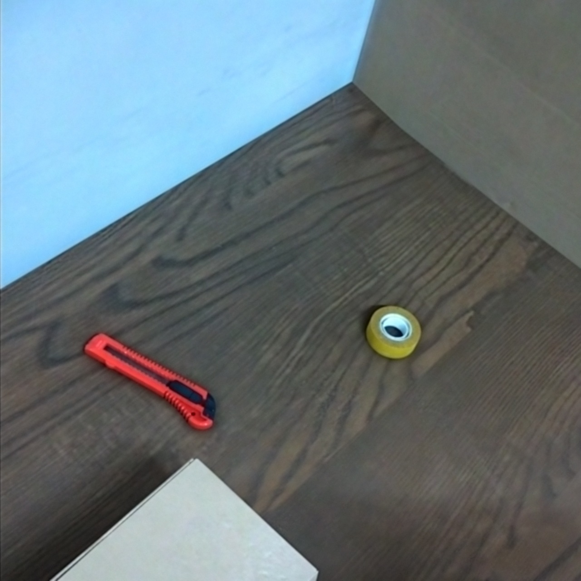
Q1. How far away from the viewer does the red box cutter located at (127,365) sit in millimetres? Number only.
A1. 946

Q2. What's the range from the camera to point (92,329) in millimetres? Number only.
A2. 976

Q3. camera to point (76,299) distance pls
Use millimetres. Number only.
A3. 994

Q4. Does the gap between the lens and point (121,416) exceed 2000 mm? (yes/no)
A4. no

Q5. Distance of point (222,137) from the lens in millimetres? Number only.
A5. 1123

Q6. what depth is point (310,345) at
Use millimetres. Number only.
A6. 1016

Q7. Not the pixel distance, the real one: how far is point (531,347) from the red box cutter located at (127,365) in millimetres? Number only.
A7. 444

